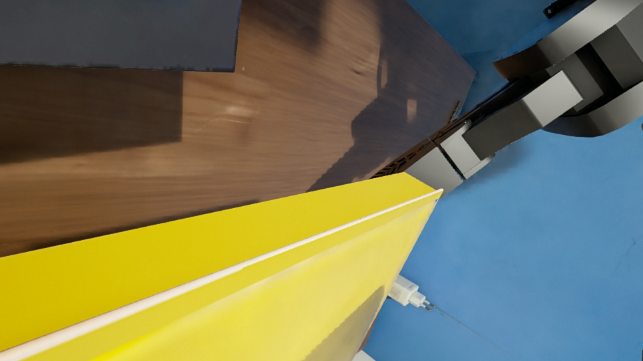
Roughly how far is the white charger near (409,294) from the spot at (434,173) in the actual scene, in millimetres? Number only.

413

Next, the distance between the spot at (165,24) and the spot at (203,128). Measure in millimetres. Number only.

126

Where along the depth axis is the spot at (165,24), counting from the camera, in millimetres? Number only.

80

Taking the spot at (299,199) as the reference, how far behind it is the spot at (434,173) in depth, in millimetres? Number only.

121

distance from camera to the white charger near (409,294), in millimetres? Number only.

559

